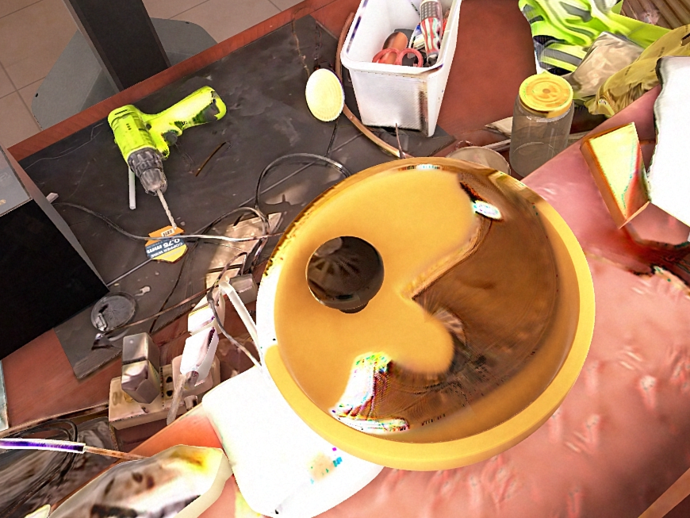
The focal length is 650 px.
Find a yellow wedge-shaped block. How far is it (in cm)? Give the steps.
Location: (612, 171)
Edge pixels: (596, 184), (644, 168)
Size in the image = sqrt((644 - 596)^2 + (184 - 168)^2) = 51 px
Real size ≈ 4.6 cm
Depth = focal length * real size / size in the image = 650 * 4.6 / 51 = 58.6 cm
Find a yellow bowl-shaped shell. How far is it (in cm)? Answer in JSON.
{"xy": [482, 235], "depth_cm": 59.3}
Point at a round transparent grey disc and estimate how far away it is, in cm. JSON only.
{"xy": [108, 319], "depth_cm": 82.8}
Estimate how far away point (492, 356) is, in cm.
53.2
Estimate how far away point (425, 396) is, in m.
0.52
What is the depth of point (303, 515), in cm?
47.5
